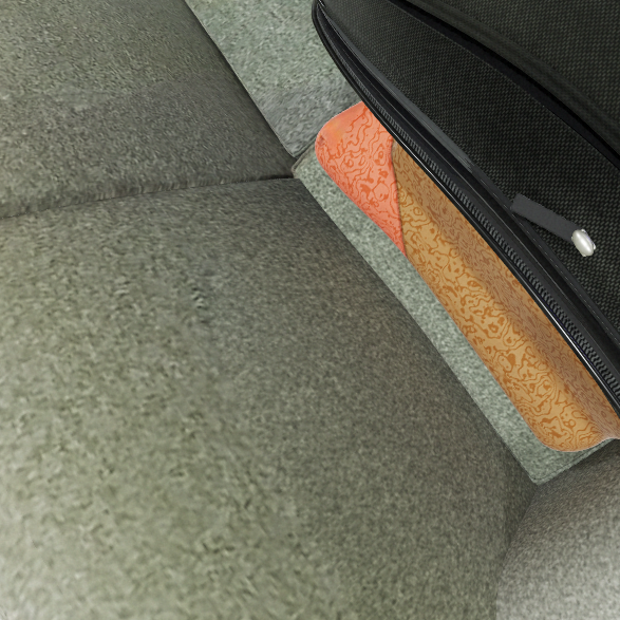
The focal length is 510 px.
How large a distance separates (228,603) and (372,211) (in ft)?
1.497

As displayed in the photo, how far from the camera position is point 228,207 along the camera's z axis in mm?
587

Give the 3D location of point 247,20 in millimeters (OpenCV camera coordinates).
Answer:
(-126, -482, 776)

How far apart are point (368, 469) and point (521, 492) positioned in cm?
24.8

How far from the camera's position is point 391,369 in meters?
0.581

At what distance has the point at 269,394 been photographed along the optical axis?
468 mm

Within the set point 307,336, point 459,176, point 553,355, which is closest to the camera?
point 459,176

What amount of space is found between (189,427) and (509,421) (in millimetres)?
420

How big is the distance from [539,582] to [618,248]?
410 millimetres

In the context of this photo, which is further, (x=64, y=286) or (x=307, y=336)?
(x=307, y=336)

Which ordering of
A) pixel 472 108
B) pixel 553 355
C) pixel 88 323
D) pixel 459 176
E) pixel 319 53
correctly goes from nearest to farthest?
pixel 472 108
pixel 459 176
pixel 88 323
pixel 553 355
pixel 319 53

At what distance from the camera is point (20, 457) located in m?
0.332

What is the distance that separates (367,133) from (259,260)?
7.58 inches

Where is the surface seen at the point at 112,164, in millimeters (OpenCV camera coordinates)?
(-219, -154, 521)

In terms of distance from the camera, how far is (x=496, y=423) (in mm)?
633

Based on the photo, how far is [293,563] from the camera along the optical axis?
383 mm

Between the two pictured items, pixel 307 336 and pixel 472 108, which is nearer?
pixel 472 108

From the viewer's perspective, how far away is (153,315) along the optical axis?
1.481ft

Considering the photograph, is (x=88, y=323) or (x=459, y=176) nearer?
(x=459, y=176)

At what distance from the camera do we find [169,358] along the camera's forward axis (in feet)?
1.431

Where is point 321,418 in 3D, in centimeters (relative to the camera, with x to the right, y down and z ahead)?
(0.9, 10.3, 48.2)

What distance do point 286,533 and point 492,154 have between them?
328mm

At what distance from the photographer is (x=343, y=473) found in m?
0.458
